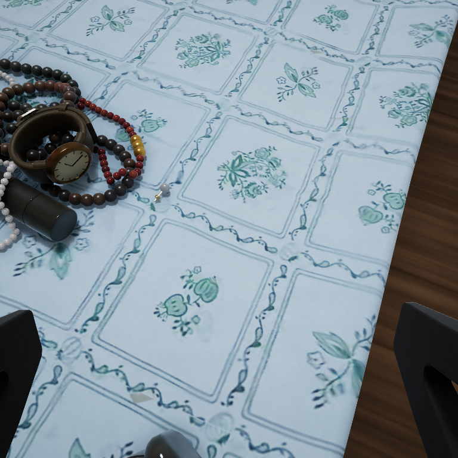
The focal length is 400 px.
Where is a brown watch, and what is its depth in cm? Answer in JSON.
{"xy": [54, 118], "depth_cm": 25.5}
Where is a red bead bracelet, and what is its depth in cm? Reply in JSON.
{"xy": [80, 106], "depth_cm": 28.8}
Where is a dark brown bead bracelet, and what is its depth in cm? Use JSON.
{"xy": [52, 188], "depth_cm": 24.7}
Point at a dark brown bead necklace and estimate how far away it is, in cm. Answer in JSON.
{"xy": [58, 75], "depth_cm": 30.0}
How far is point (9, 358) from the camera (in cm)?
8.7
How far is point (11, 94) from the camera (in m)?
0.284
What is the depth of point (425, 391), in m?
0.083
